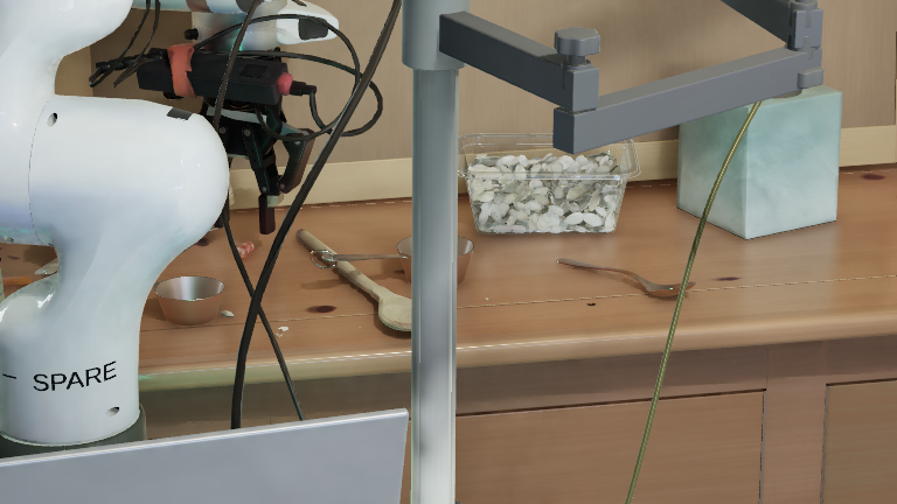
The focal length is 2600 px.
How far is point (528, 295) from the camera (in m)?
2.353
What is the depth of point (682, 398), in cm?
236.9
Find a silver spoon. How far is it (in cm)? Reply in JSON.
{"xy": [665, 289], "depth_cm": 232.3}
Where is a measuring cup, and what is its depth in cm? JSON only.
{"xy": [403, 250], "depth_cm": 239.6}
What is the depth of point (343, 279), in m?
2.394
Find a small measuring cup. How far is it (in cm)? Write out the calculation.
Pixel: (186, 300)
Opposite edges: (158, 301), (220, 301)
Size in the image = 220 - 158 = 62 px
Actual size: about 5.4 cm
Depth = focal length * actual size / size in the image = 2600 * 5.4 / 62 = 226.5 cm
